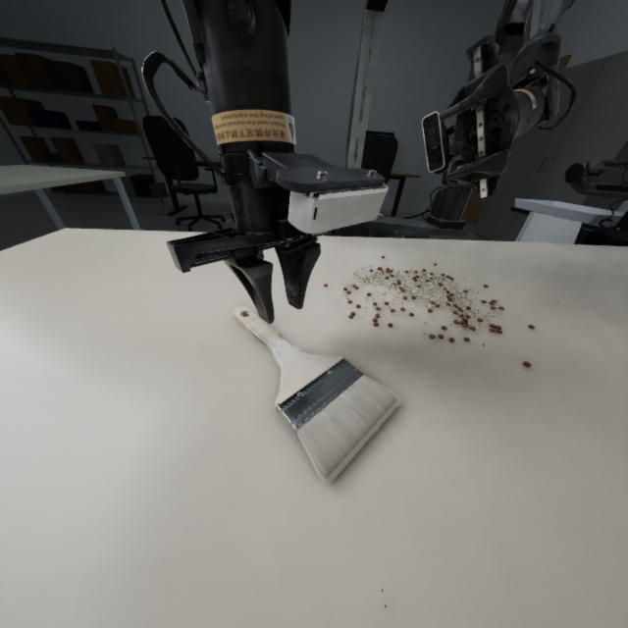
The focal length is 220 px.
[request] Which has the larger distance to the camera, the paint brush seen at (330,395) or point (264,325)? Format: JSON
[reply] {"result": "point (264,325)"}
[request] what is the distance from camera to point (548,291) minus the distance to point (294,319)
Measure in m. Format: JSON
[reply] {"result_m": 0.120}
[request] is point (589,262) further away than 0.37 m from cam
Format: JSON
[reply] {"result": true}
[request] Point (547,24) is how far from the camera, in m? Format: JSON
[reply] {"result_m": 0.334}
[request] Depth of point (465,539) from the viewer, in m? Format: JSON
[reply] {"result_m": 0.144}
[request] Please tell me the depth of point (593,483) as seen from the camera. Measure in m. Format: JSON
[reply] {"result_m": 0.175}
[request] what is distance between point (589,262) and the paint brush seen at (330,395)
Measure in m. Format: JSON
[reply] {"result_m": 0.847}
